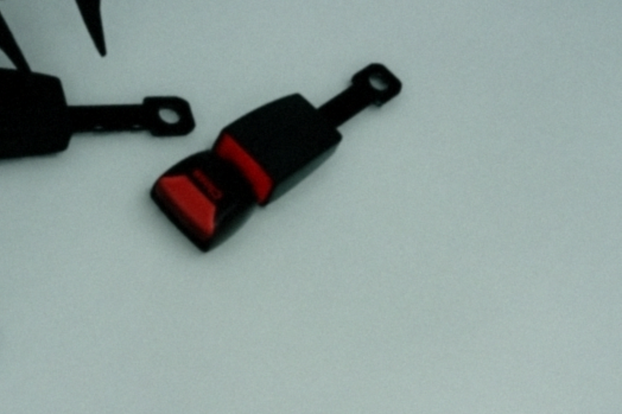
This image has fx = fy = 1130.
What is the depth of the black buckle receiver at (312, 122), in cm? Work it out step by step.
Actual size ≈ 4.6 cm
Endpoints: (290, 94), (335, 151)
Size in the image = √((335 − 290)² + (151 − 94)²) = 73 px
Distance from the camera = focal length × actual size ÷ size in the image = 1130 × 4.6 ÷ 73 = 71.2 cm
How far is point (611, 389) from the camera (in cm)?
69.0
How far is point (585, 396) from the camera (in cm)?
68.2
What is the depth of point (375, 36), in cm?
80.0
